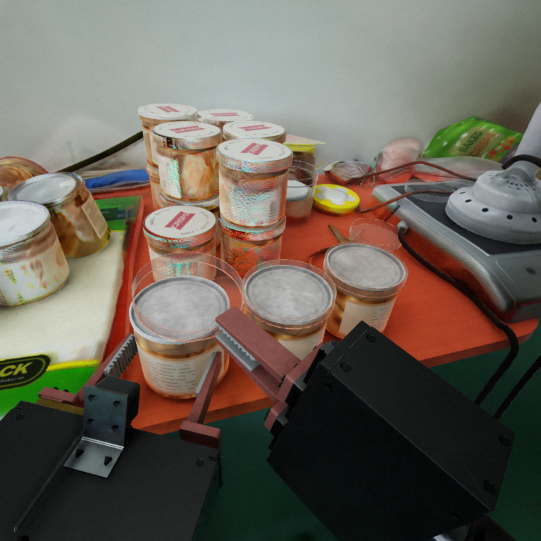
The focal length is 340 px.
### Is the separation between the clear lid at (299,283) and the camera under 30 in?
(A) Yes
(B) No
A

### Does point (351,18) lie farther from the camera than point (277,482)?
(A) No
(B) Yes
A

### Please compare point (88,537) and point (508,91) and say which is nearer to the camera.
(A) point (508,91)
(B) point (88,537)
B

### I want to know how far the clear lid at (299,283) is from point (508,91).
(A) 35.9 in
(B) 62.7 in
A

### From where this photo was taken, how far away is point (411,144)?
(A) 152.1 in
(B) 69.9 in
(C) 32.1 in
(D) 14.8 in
C

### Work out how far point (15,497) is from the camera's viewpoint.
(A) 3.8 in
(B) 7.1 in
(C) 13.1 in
B

